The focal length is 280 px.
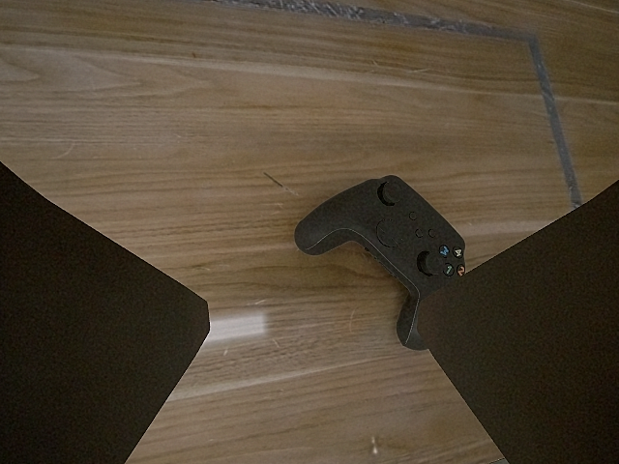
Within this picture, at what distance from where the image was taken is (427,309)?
0.298 ft

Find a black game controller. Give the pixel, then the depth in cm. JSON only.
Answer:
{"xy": [366, 213], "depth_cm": 22.3}

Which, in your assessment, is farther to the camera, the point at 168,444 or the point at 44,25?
the point at 44,25

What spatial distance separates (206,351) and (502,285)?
0.216 metres

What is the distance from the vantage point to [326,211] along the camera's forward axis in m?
0.223

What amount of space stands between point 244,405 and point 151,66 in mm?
299

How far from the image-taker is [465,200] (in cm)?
30.6

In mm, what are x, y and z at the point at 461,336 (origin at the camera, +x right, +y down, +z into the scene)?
(39, 27, 71)

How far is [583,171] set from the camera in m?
0.363

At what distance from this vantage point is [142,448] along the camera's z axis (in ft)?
0.640

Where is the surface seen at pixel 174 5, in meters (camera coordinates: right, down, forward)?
(-0.128, -0.216, 0.263)

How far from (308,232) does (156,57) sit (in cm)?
21.1

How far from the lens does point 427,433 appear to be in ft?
0.812

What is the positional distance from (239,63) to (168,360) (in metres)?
0.280

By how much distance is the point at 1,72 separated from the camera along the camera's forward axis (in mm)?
217

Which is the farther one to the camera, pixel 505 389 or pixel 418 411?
pixel 418 411

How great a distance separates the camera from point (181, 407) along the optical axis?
0.674 feet

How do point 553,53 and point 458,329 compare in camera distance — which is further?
point 553,53
